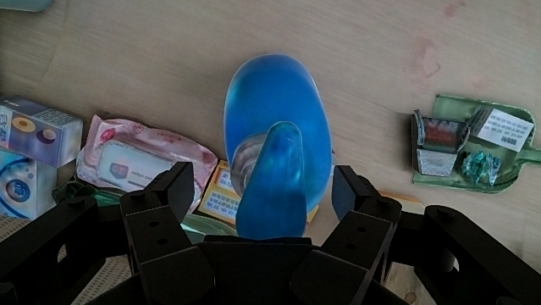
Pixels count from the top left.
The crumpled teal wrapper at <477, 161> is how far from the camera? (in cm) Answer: about 37.3 centimetres
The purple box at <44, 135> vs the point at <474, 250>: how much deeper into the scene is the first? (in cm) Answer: about 26.1 centimetres
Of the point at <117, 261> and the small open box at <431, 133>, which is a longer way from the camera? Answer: the point at <117, 261>
